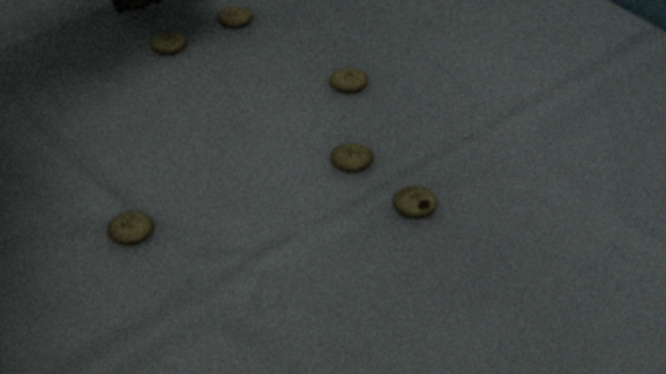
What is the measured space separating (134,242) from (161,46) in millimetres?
181

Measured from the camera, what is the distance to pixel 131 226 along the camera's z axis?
56.7 centimetres

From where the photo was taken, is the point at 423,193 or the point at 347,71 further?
the point at 347,71

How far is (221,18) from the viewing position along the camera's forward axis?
0.721 m

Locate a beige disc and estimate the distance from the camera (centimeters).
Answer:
(415, 202), 58.1 centimeters

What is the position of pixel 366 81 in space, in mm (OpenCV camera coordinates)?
(21, -66, 668)

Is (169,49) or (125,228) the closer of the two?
(125,228)

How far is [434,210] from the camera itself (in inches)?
22.82

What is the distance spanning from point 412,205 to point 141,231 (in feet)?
0.483

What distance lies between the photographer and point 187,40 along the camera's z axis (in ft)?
2.309

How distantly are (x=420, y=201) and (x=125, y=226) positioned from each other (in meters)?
0.160

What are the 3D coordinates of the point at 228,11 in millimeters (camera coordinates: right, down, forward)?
(-72, -119, 726)

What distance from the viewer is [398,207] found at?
58.0 cm

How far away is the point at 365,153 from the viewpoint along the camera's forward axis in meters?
0.613

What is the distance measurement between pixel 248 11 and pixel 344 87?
0.357 feet

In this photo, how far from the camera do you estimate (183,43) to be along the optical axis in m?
0.700

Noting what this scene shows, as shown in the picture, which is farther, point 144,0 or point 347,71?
point 144,0

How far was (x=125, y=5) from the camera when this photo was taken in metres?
0.717
